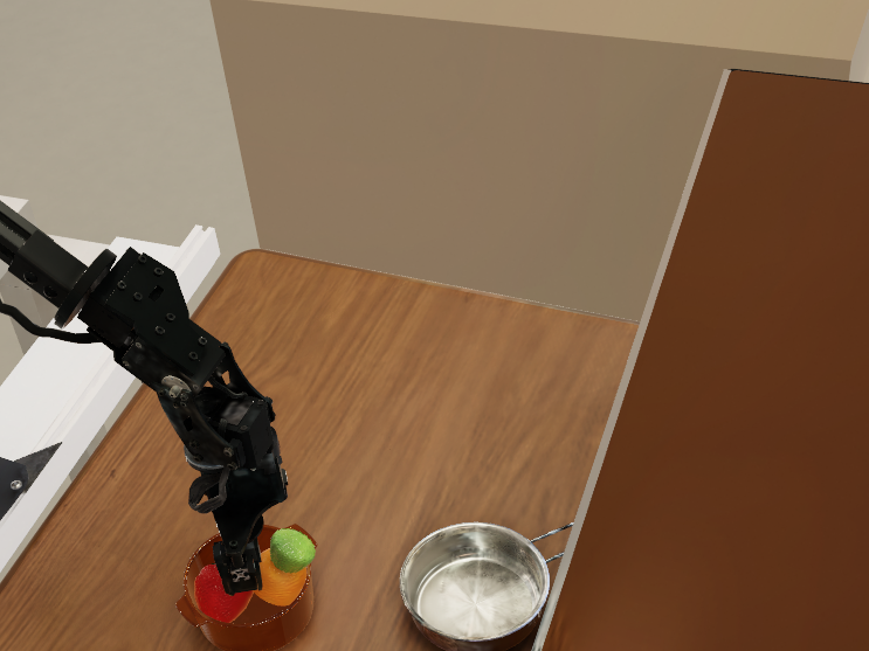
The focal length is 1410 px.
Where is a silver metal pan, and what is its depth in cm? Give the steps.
Location: (496, 574)
Opposite edges: (400, 589), (548, 589)
Span in pixels = 548 - 400 = 148 px
True span ≈ 9.5 cm
Distance = focal length * true span / span in pixels = 1410 * 9.5 / 148 = 90.5 cm
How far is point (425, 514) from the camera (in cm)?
99.8
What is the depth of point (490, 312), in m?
1.139
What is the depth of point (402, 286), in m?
1.179
